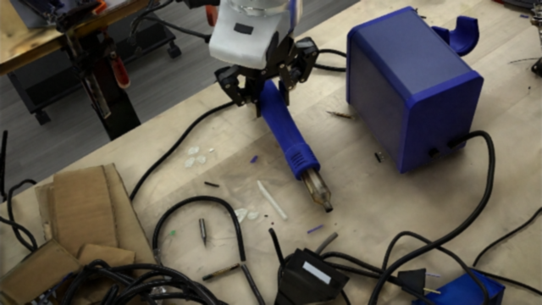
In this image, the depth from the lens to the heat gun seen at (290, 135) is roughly 29.2 inches.
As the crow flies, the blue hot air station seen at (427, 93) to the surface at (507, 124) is 8.0 inches.
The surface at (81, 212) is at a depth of 27.7 inches.
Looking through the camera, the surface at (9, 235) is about 29.2 inches away.
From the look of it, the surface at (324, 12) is 94.6 inches from the camera.
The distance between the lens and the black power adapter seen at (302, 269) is 24.4 inches.
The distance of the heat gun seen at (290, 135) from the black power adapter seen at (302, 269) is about 7.7 inches.
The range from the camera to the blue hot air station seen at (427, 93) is 25.0 inches.
